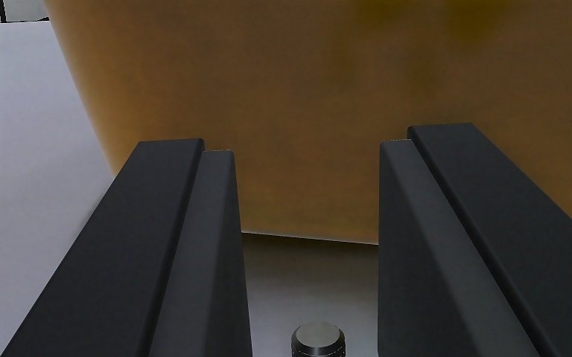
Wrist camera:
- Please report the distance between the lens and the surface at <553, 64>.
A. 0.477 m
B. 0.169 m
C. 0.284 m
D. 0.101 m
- D
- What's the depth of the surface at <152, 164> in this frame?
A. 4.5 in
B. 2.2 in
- B
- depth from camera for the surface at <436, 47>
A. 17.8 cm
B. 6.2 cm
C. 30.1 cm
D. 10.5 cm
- D
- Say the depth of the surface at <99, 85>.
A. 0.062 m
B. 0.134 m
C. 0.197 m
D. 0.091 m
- B
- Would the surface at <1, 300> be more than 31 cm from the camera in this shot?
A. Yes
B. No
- B
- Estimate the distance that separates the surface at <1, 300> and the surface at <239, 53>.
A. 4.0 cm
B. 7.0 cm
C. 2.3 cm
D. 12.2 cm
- B
